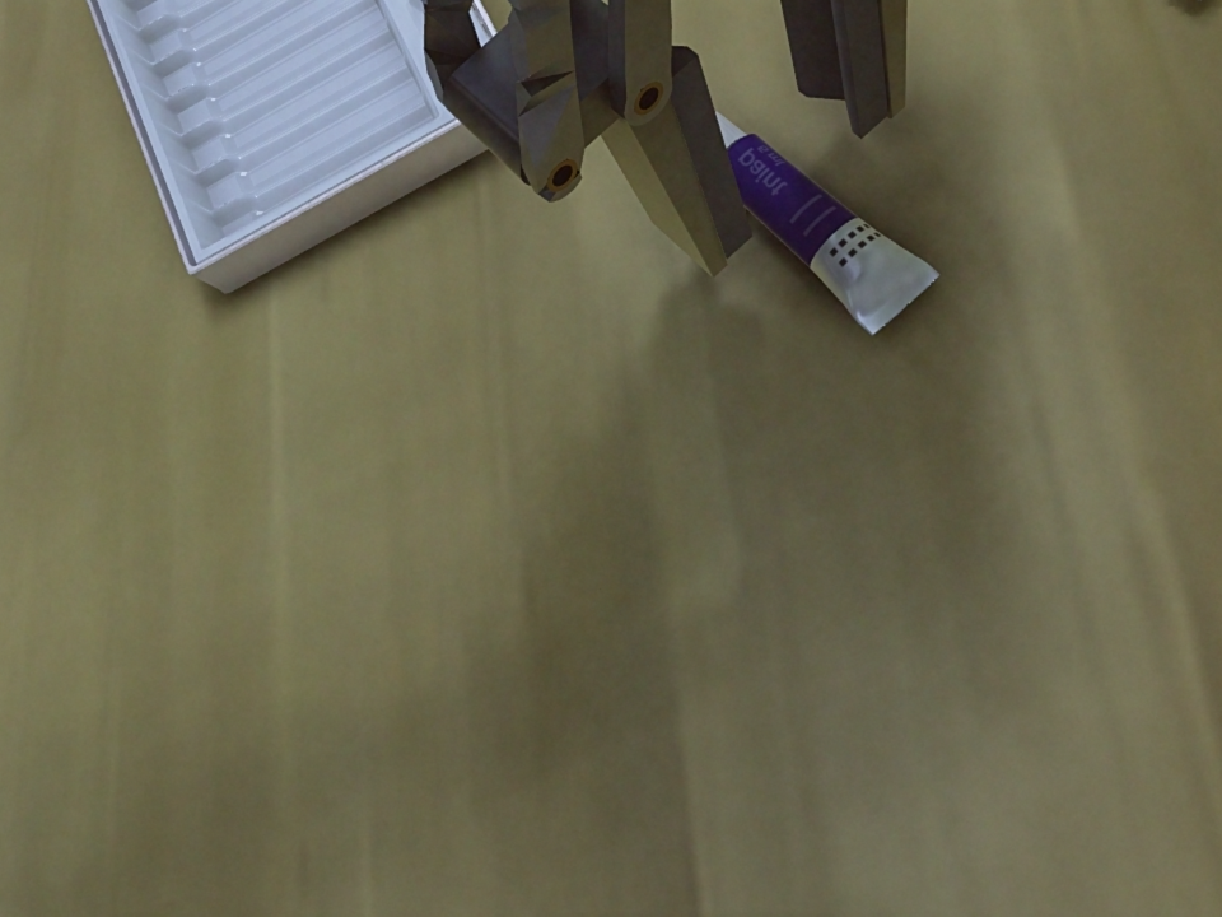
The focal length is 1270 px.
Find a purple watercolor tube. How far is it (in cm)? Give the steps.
Location: (894, 274)
Edges: (739, 139), (906, 306)
Apparent size = sqrt((906 - 739)**2 + (306 - 139)**2) = 236 px
Physical size ~ 5.2 cm
Distance from the camera = focal length * physical size / apparent size = 1270 * 5.2 / 236 = 28.0 cm
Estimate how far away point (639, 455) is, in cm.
28.1
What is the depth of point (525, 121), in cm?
19.2
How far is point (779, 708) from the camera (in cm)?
25.5
